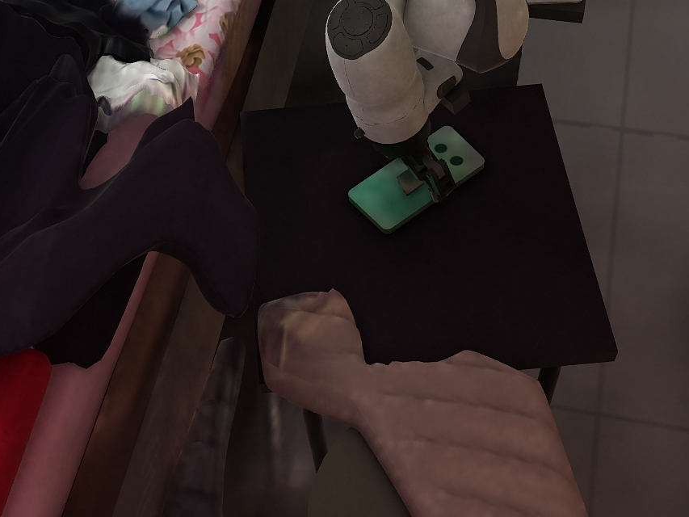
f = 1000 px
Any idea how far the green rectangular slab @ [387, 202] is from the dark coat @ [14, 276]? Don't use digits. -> five hundred thirty-six millimetres
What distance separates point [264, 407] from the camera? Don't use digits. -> one thousand six hundred sixty-one millimetres
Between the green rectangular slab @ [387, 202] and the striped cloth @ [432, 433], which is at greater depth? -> the green rectangular slab
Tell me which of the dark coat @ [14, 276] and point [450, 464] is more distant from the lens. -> point [450, 464]
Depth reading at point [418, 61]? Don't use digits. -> one thousand one hundred forty-three millimetres
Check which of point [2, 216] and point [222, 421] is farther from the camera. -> point [222, 421]
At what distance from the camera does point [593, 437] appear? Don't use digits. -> one thousand six hundred eight millimetres
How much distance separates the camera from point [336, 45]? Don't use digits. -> one thousand fourteen millimetres
